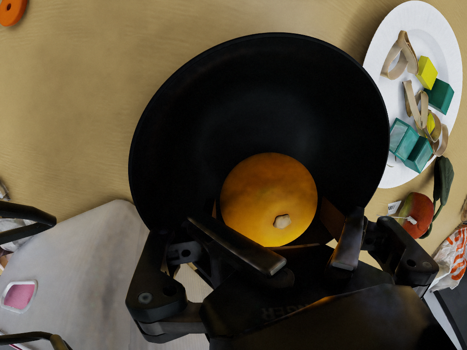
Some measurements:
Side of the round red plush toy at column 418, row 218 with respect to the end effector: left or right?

Right, as far as I can tell.

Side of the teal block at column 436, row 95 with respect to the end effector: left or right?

Right, as far as I can tell.

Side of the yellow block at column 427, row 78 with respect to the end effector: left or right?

Right, as far as I can tell.

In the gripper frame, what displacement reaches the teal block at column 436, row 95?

It's 20.4 cm to the right, 11.7 cm up and 0.9 cm forward in the gripper's frame.

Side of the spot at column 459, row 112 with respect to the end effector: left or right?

Right, as far as I can tell.

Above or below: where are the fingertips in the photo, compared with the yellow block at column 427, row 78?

The fingertips appear below the yellow block at column 427, row 78 in the photo.

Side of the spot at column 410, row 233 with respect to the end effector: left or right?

Right, as far as I can tell.

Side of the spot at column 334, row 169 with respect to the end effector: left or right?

Right, as far as I can tell.

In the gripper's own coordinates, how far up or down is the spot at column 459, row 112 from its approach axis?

The gripper's vertical error to the spot at column 459, row 112, expressed in its own frame, is 11.6 cm up.

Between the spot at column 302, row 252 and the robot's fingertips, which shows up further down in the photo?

The spot at column 302, row 252 is further down in the photo.

